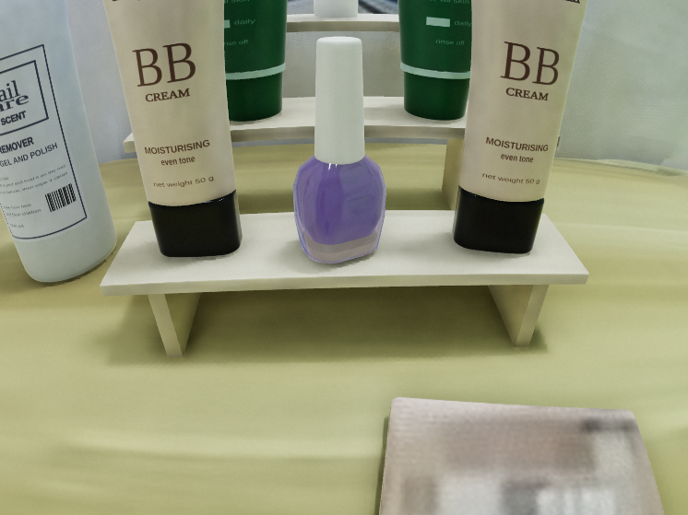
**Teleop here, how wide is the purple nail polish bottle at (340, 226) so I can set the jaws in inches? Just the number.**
1.3

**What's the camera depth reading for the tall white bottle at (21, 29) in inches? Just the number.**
5.9

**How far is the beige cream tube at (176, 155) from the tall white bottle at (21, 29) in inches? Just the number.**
4.5

